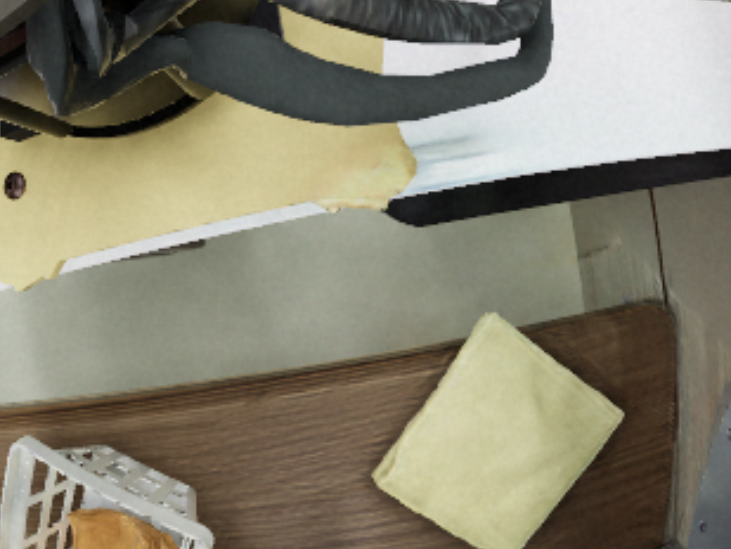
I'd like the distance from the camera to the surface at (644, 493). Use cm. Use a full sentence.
Looking through the camera, the surface at (644, 493) is about 24.6 cm away.
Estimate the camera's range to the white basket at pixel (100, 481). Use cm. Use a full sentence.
The white basket at pixel (100, 481) has a depth from the camera of 17.4 cm.
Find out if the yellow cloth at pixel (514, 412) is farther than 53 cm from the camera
No
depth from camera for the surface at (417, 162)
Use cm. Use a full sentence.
The z-distance from the camera to the surface at (417, 162) is 12.5 cm.
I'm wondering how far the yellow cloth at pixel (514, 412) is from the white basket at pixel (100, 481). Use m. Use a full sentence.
Measured in 3D, the distance from the white basket at pixel (100, 481) to the yellow cloth at pixel (514, 412) is 0.197 m.
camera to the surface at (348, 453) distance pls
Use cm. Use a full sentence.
Along the camera's viewing axis, the surface at (348, 453) is 23.6 cm out.
